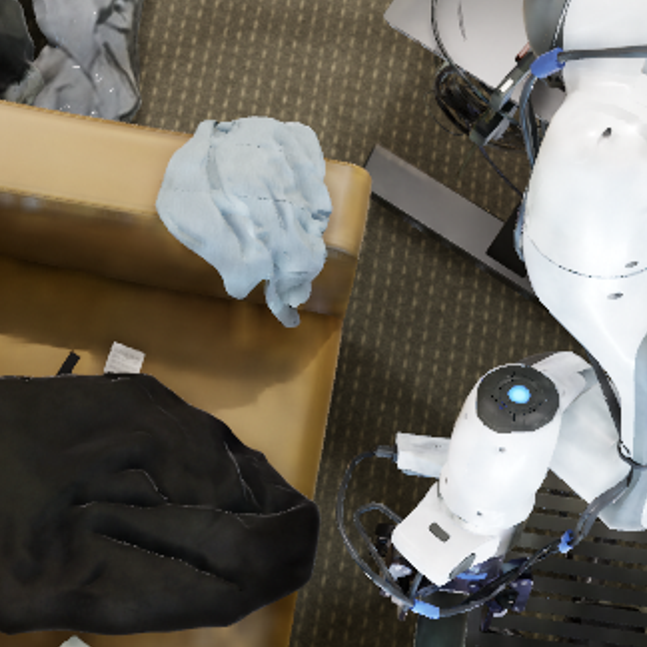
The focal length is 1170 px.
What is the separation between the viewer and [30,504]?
52.49 inches

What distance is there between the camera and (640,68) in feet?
2.557

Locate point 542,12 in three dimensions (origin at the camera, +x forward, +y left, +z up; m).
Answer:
(0.804, -0.150, 0.212)

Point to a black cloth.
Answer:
(148,520)

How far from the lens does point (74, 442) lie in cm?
138.4

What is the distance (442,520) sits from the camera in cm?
105.2

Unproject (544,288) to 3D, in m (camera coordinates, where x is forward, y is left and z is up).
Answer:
(0.882, -0.166, 0.026)

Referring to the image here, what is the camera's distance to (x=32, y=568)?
1.314 metres

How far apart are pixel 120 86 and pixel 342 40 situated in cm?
41.1

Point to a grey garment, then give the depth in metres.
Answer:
(94,60), 2.019 metres

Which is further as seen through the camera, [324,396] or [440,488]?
[324,396]

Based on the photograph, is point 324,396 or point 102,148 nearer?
point 102,148

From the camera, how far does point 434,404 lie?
1973mm

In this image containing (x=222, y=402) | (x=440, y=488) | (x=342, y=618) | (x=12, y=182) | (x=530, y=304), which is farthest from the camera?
(x=530, y=304)

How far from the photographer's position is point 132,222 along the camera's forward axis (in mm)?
1335

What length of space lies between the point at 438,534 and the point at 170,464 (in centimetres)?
43.7

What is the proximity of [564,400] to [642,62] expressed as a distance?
1.081 ft

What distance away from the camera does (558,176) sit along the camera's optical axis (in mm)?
796

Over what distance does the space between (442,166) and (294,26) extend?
371 mm
